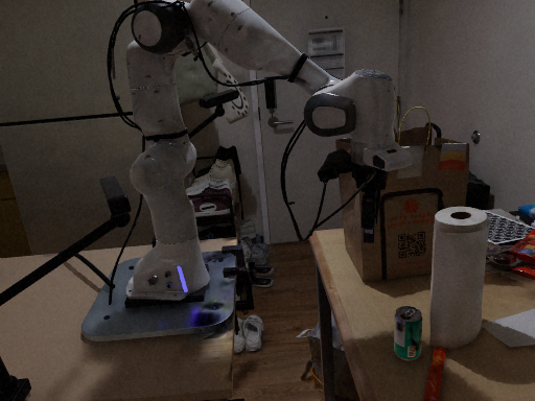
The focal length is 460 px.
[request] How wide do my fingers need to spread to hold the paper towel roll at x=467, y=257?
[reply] 4.6in.
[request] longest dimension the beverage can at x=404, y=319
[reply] 4.5in.
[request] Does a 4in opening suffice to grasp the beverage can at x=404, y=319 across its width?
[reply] Yes.
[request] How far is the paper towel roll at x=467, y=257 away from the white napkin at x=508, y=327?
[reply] 10.5in.
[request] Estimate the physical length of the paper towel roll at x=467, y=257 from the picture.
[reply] 12.3in.
